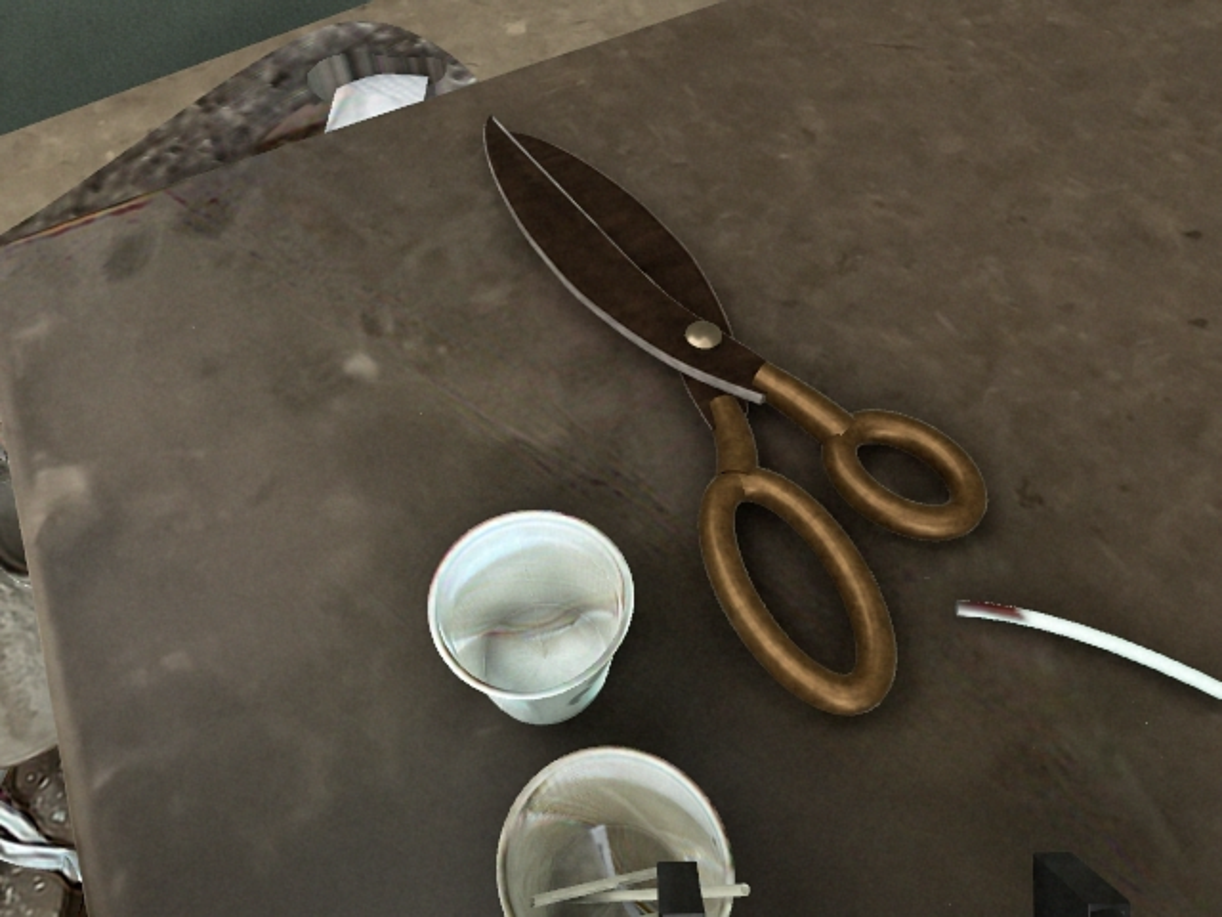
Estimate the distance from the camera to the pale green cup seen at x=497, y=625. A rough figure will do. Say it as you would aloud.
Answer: thirty centimetres
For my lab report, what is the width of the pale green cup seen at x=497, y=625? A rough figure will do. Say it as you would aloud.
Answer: five centimetres
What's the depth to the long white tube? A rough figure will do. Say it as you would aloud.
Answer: twenty-nine centimetres
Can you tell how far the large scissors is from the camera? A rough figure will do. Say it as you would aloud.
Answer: thirty-seven centimetres
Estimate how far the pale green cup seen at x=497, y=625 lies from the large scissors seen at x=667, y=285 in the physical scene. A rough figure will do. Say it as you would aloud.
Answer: fourteen centimetres
